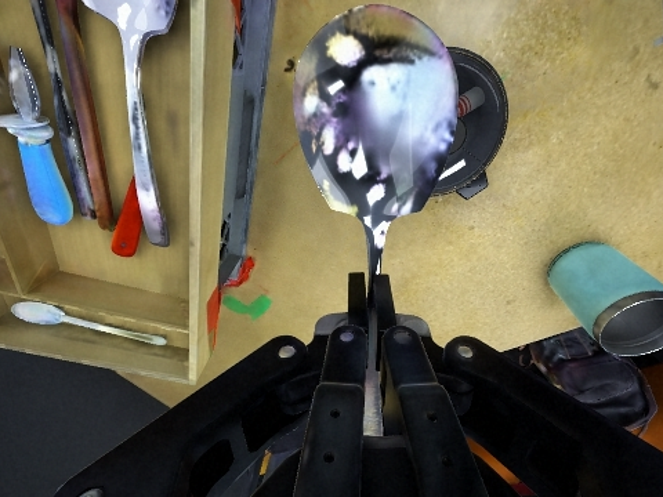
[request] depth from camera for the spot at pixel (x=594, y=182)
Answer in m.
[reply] 0.327
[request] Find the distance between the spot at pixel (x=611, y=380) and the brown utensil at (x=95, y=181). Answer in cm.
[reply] 165.4
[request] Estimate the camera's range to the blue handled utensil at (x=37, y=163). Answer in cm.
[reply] 23.6
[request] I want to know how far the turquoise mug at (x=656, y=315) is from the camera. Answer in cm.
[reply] 31.5
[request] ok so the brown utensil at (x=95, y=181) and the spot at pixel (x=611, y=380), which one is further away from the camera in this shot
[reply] spot at pixel (x=611, y=380)
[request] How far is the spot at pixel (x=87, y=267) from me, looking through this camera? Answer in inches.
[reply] 12.2
